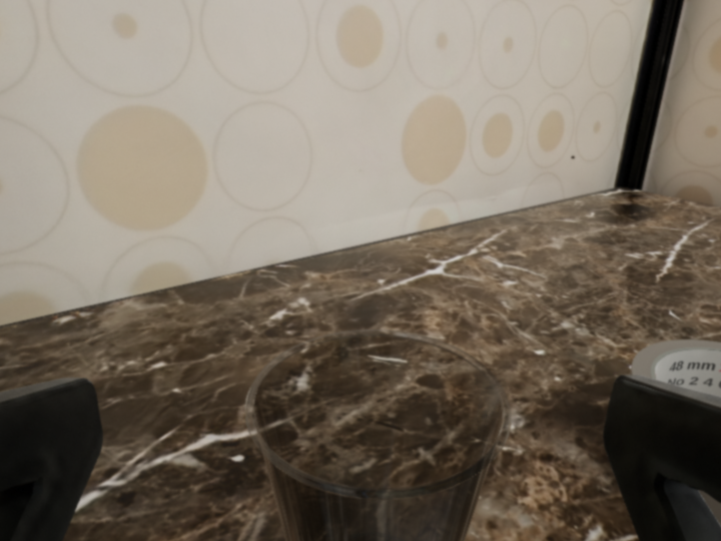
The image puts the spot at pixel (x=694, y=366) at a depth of 10 inches.
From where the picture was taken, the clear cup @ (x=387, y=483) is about 8 inches away.
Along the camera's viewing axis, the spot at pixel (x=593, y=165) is 32 inches out.
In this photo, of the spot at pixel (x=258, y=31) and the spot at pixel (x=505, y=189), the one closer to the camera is the spot at pixel (x=258, y=31).
